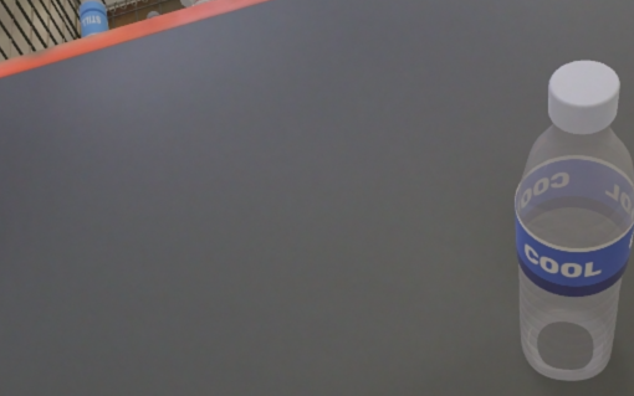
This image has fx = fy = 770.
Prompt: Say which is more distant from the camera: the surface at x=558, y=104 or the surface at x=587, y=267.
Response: the surface at x=587, y=267

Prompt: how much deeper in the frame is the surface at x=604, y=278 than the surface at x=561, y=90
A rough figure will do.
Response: 7 centimetres

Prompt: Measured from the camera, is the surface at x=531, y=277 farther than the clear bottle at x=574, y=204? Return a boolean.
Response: true

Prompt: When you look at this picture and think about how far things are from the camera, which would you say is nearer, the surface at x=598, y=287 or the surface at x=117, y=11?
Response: the surface at x=598, y=287

